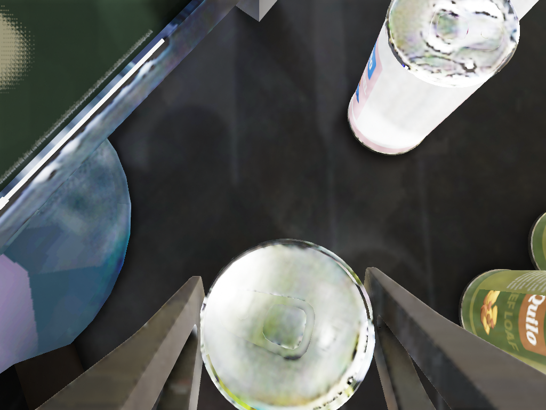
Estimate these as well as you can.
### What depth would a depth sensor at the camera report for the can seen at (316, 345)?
Judging by eye, the can seen at (316, 345) is 107 millimeters from the camera.

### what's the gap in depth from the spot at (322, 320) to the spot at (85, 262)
The additional distance from the camera to the spot at (85, 262), beyond the spot at (322, 320), is 99 millimeters.

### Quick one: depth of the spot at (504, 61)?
The depth at the spot at (504, 61) is 140 millimeters.

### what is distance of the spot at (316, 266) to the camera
Looking through the camera, the spot at (316, 266) is about 112 millimeters away.

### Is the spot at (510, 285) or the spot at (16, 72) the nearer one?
In this photo, of the spot at (510, 285) and the spot at (16, 72), the one closer to the camera is the spot at (16, 72).

